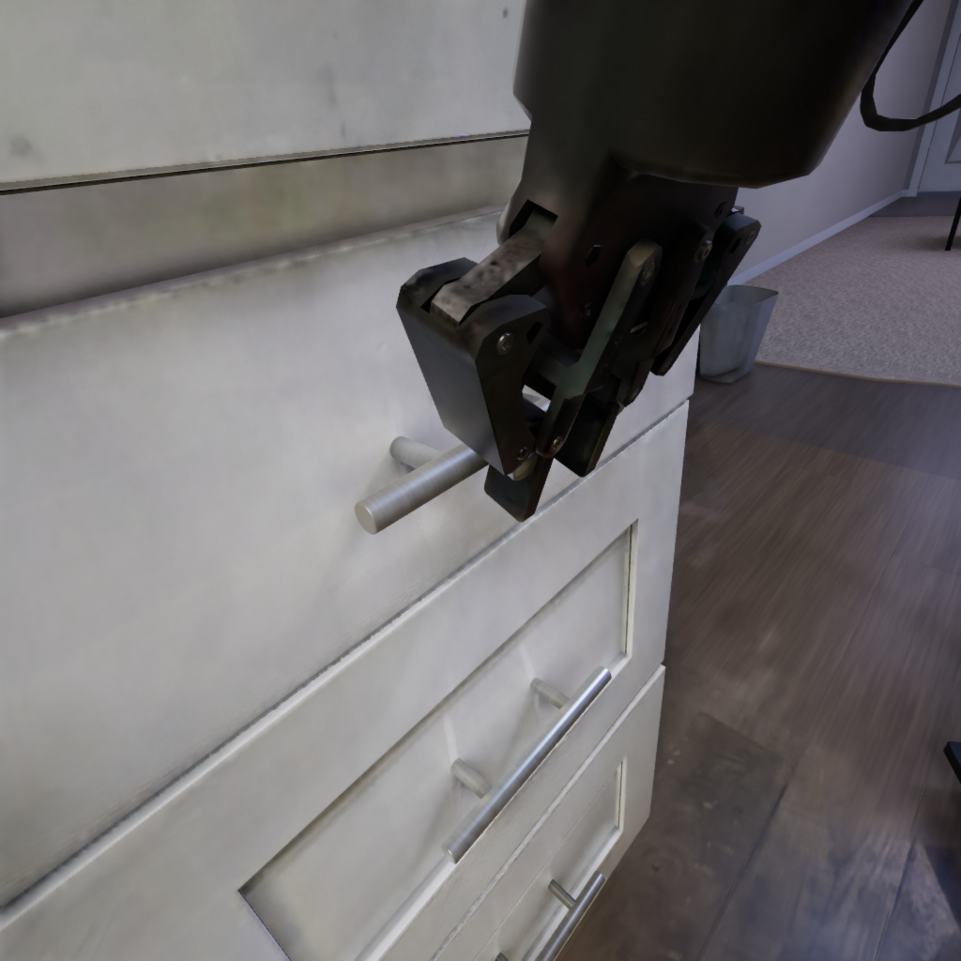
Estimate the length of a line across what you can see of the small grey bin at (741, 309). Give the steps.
Physical size ≈ 39.5 cm
Edge pixels: (713, 380), (748, 285)
Size in the image = sqrt((748 - 713)^2 + (380 - 285)^2) = 101 px
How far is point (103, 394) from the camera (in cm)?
14.0
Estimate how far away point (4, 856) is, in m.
0.16
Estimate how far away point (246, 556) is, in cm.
18.3
